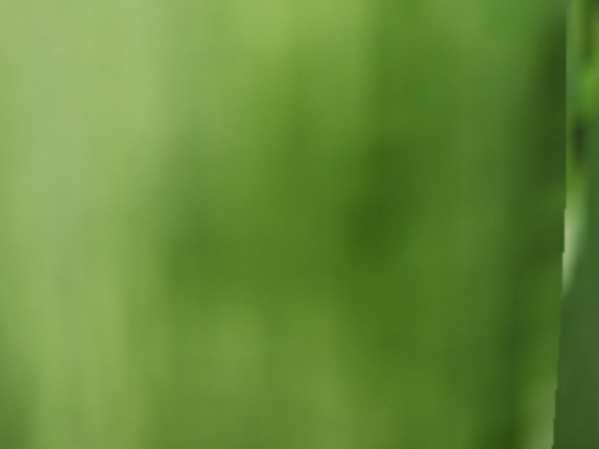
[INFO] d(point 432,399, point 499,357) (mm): 5
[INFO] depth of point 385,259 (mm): 84
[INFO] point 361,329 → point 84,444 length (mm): 21
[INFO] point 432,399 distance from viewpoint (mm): 88
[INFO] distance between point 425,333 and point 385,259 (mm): 6
